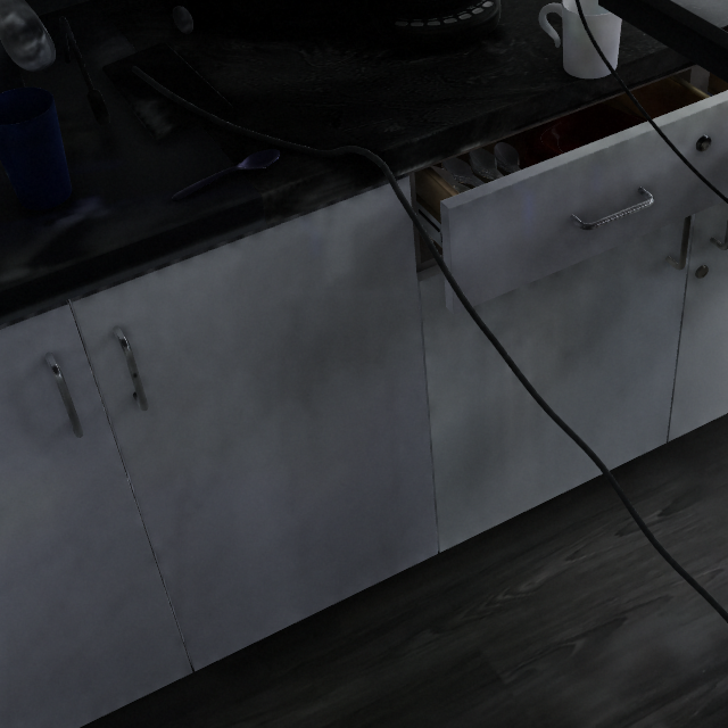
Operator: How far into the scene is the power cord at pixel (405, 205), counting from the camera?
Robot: 4.3 feet.
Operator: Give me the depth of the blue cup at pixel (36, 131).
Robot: 4.1 feet.
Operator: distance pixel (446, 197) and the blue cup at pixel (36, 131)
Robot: 1.6 feet.
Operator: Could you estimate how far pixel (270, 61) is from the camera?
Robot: 5.0 feet.
